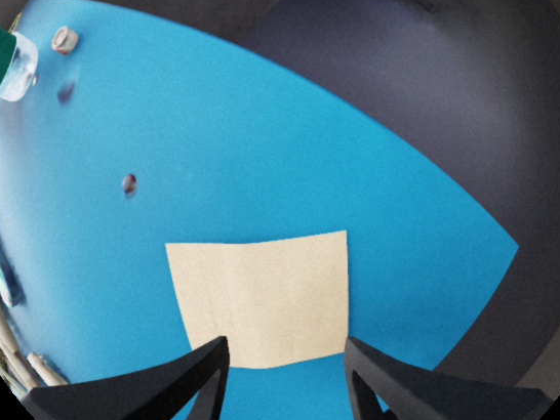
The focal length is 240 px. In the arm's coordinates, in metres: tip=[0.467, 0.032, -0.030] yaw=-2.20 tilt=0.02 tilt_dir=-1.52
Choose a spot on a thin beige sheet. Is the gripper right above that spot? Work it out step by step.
Thin beige sheet: pixel (264, 306)
Where the gripper would land: (285, 304)
Gap right in the image ≈ -0.012 m
Gap up in the image ≈ -0.001 m
Image right, in the arm's axes = (cos(yaw), sin(yaw)) = (cos(-2.20), sin(-2.20)) = (-0.589, -0.808)
Image up, in the arm's axes = (-sin(yaw), cos(yaw)) = (0.808, -0.589)
Move = gap right × image right + gap up × image up = -0.012 × (-0.589, -0.808) + (-0.001) × (0.808, -0.589) = (0.006, 0.010) m
New position = tip + move = (0.467, 0.032) + (0.006, 0.010) = (0.473, 0.042) m
Distance to move = √(0.006² + 0.010²) = 0.012 m
Lined up (within 0.02 m)? 0.012 < 0.02, so yes
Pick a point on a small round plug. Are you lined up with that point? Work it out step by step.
Small round plug: pixel (63, 39)
Where the gripper would land: (285, 304)
Gap right in the image ≈ -0.176 m
Gap up in the image ≈ 0.180 m
Image right, in the arm's axes = (cos(yaw), sin(yaw)) = (cos(-2.20), sin(-2.20)) = (-0.589, -0.808)
Image up, in the arm's axes = (-sin(yaw), cos(yaw)) = (0.808, -0.589)
Move = gap right × image right + gap up × image up = -0.176 × (-0.589, -0.808) + 0.180 × (0.808, -0.589) = (0.249, 0.036) m
New position = tip + move = (0.467, 0.032) + (0.249, 0.036) = (0.716, 0.068) m
Distance to move = √(0.249² + 0.036²) = 0.252 m
Lined up (within 0.02 m)? 0.252 ≥ 0.02, so no
